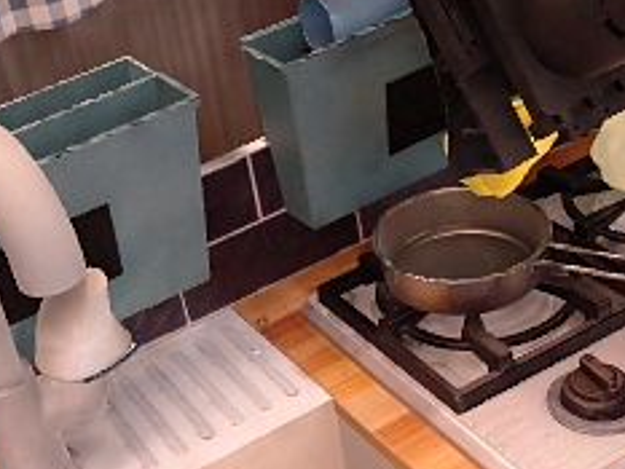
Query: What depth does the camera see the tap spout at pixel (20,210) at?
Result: 387 millimetres.
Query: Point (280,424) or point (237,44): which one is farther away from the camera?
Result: Point (237,44).
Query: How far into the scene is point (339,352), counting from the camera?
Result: 642 millimetres.
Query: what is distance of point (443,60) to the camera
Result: 556 millimetres.
